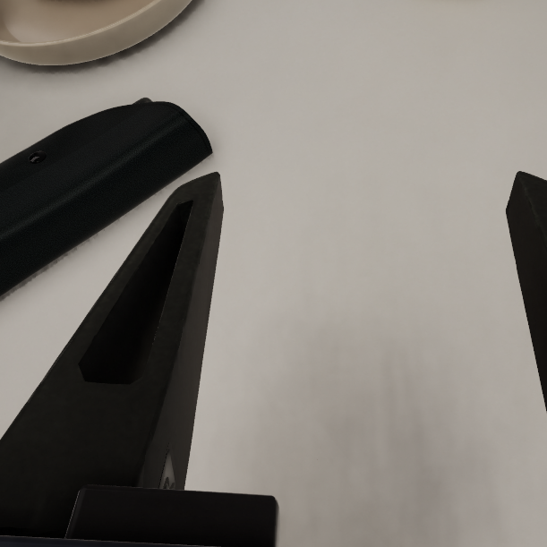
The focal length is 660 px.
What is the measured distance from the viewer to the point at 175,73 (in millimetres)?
451

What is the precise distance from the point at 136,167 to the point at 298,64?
13.6cm

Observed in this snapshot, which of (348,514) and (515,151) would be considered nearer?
(348,514)

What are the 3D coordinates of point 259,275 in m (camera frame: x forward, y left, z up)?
(0.360, 0.008, -0.001)

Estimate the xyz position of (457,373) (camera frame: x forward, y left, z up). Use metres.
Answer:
(0.313, -0.087, -0.047)

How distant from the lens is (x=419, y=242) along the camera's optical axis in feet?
1.155

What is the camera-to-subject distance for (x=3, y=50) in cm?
45.2

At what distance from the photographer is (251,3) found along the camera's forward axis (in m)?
0.474

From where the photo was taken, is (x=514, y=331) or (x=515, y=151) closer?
(x=514, y=331)

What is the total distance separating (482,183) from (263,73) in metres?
0.164

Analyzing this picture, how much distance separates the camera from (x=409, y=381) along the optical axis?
1.034 ft

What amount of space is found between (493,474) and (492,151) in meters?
0.180

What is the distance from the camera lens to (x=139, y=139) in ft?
1.229

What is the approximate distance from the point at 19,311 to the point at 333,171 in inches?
7.78

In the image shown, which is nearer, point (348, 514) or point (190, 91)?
point (348, 514)

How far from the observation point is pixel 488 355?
315mm

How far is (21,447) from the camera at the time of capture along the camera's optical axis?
0.070 m
